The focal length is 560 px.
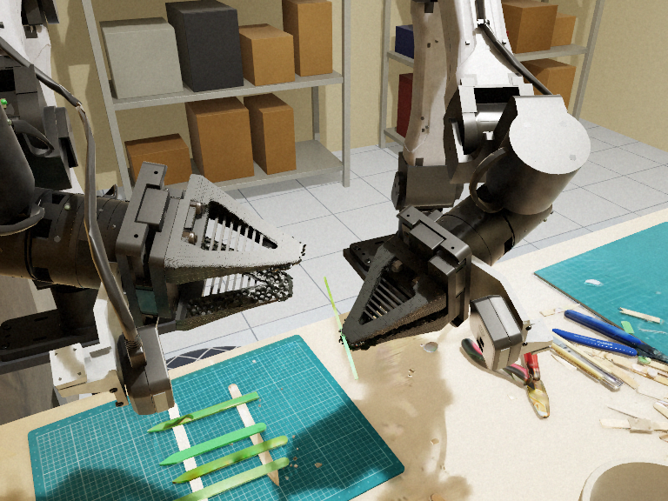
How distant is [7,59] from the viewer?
37.8 centimetres

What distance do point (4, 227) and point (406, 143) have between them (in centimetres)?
53.3

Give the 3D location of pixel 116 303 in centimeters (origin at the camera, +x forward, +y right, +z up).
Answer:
(26.5, -10.2, -2.5)

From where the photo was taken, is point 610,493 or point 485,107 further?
point 485,107

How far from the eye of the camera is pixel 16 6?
1.448 ft

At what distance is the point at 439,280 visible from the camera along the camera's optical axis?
41.1 cm

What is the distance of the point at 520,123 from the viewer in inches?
15.59

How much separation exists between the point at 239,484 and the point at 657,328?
0.518m

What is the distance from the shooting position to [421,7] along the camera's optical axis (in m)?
0.630

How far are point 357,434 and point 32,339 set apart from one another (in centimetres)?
39.4

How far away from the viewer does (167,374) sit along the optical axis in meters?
0.306

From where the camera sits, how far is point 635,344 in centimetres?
64.2

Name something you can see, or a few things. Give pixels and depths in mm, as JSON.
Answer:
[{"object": "blue nippers", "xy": [586, 322], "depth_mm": 678}, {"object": "light green stick", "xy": [237, 482], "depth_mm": 494}, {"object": "green cutting mat", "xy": [358, 457], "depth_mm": 520}, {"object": "red handled pliers", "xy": [542, 404], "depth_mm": 569}]

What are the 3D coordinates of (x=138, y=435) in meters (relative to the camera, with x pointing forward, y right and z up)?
(0.545, -0.189, -0.179)

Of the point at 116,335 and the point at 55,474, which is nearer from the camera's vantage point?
the point at 116,335

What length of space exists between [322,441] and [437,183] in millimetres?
363

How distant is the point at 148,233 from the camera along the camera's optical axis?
0.318 m

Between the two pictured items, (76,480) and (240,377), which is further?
(240,377)
